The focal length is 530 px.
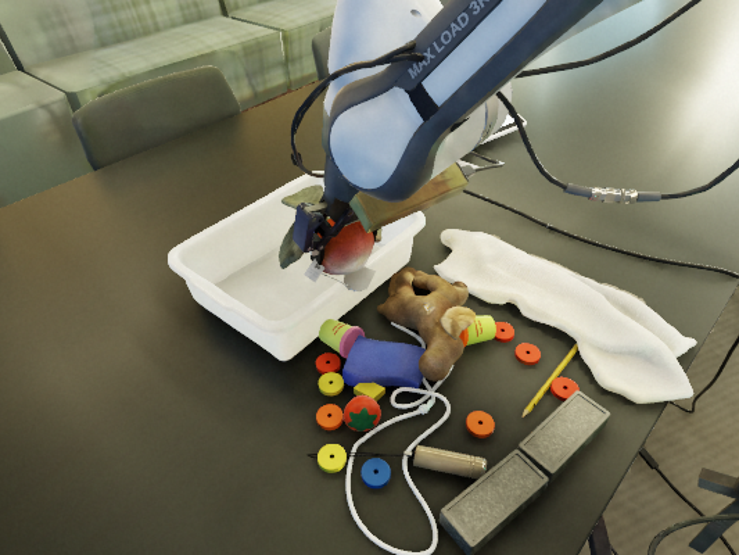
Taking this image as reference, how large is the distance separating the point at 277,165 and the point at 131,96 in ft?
1.297

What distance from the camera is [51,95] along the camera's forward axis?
6.608 ft

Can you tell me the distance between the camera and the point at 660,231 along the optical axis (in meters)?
1.002

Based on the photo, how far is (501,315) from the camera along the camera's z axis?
0.844 metres

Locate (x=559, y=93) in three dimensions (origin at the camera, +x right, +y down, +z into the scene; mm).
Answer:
(537, -520, 1501)

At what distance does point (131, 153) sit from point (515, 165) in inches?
36.74

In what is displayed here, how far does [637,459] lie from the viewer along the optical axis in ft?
4.722

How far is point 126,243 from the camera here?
101.6 centimetres

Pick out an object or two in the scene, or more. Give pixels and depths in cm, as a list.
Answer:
- cream cloth (544, 287): 84.8 cm
- chair (99, 129): 123.0 cm
- whiteboard eraser (461, 515): 57.7 cm
- blue sponge (381, 369): 73.4 cm

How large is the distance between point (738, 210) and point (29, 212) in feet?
4.747

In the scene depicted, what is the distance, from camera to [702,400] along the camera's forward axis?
157.9cm

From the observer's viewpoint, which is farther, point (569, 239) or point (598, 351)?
point (569, 239)

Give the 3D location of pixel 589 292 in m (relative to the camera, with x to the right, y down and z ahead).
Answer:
(0.334, 0.022, 0.804)

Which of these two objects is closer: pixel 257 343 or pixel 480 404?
pixel 480 404

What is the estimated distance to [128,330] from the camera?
83.8 cm

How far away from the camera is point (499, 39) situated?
312 millimetres

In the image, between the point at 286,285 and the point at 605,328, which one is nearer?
the point at 605,328

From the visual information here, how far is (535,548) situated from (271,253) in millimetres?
632
